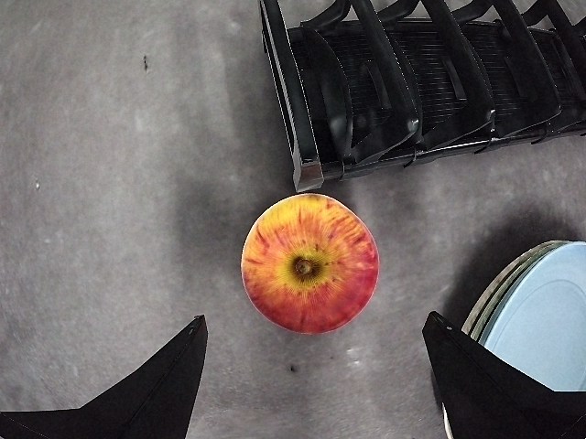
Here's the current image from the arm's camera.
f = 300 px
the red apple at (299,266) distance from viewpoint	12.9 cm
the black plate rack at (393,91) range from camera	12.7 cm
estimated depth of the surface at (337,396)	18.7 cm
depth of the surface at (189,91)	19.9 cm
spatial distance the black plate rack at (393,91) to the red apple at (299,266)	9.1 cm
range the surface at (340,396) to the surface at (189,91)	24.4 cm
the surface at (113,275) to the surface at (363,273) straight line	17.4 cm
